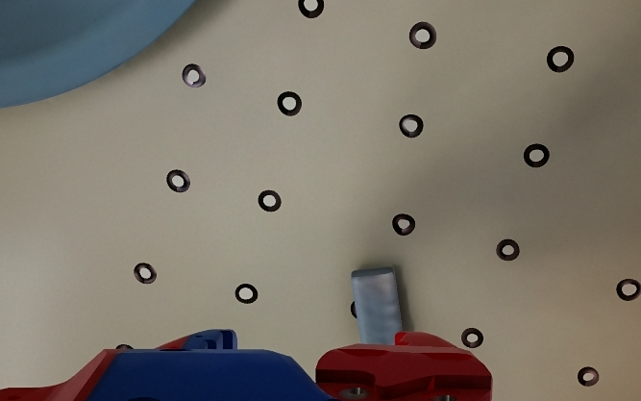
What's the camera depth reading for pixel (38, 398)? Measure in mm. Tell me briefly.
Judging by eye, pixel (38, 398) is 107mm from the camera.
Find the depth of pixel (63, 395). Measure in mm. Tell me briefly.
The depth of pixel (63, 395) is 98mm.
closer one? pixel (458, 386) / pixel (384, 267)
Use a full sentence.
From the camera's viewpoint, the closer of pixel (458, 386) and pixel (384, 267) is pixel (458, 386).
